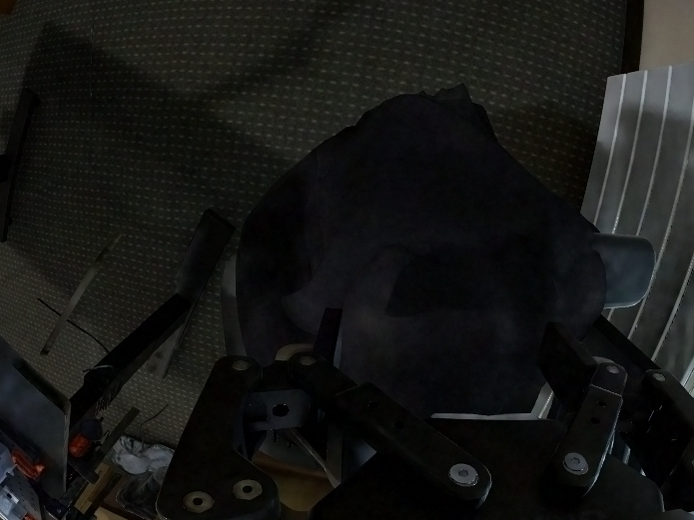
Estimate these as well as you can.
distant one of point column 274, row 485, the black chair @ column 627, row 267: The black chair @ column 627, row 267.
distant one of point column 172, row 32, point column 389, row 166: Point column 172, row 32.
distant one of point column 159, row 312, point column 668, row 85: Point column 159, row 312.
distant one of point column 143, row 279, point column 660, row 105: Point column 143, row 279.
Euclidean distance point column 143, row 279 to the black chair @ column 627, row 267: 118.3 cm.
